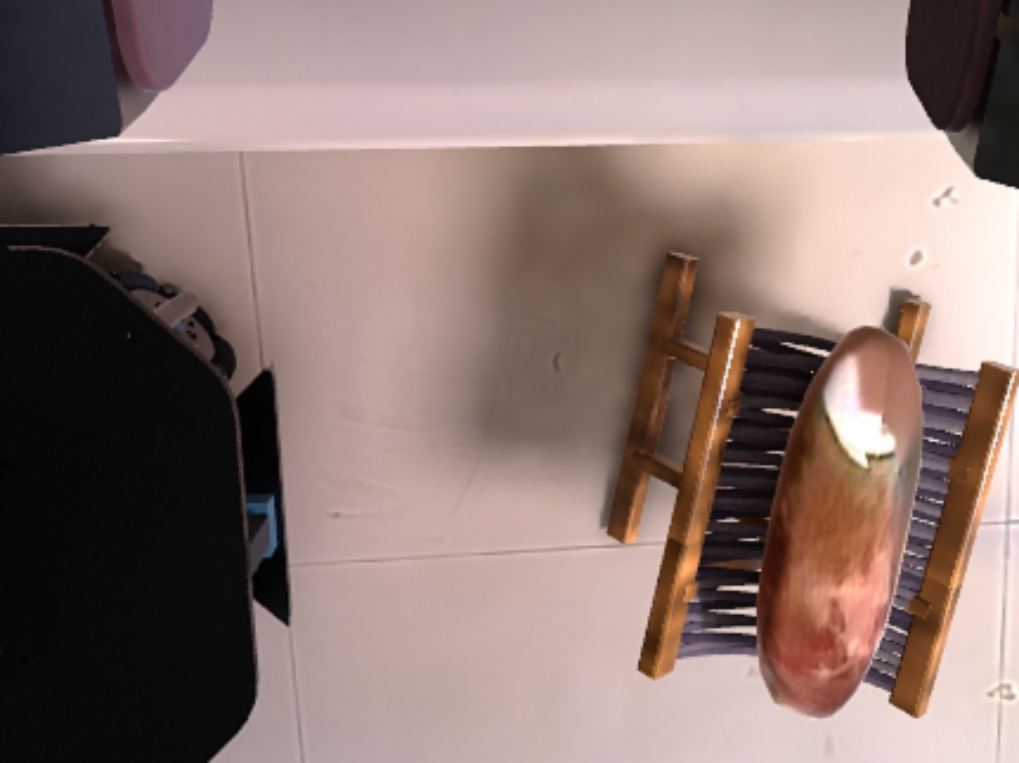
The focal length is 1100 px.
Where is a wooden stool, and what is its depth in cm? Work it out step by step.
Position in the image: (727, 381)
Edge pixels: (670, 673), (747, 316)
Span in pixels = √((747 - 670)² + (673 - 316)²) = 365 px
True span ≈ 31.7 cm
Depth = focal length × true span / span in pixels = 1100 × 31.7 / 365 = 95.5 cm
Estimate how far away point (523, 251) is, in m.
1.13
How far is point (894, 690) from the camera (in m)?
0.96
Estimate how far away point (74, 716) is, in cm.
92.5
